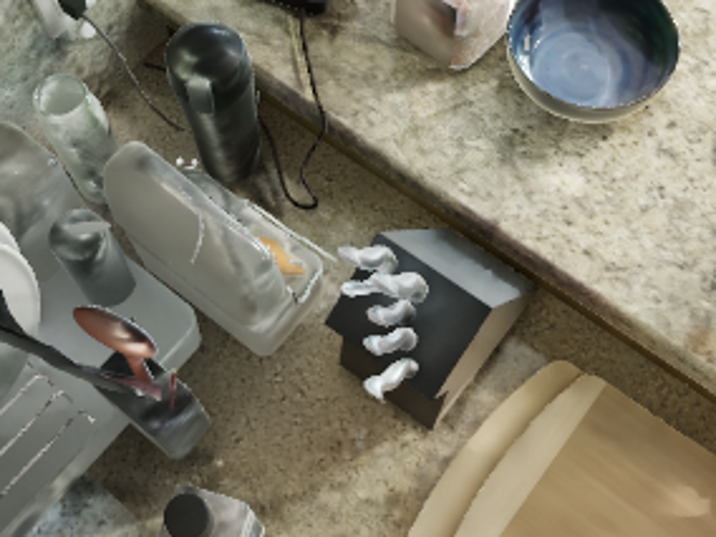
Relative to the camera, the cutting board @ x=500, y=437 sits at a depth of 0.962m.
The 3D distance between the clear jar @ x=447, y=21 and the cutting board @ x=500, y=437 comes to 0.457m.
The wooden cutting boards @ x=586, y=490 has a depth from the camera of 0.921m.
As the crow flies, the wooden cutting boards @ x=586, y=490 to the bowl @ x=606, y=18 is 0.540m.
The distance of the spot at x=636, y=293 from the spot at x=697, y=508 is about 0.227m.
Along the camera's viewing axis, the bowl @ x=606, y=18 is 1.051m out.
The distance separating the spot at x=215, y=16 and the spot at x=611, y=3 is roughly 0.471m.
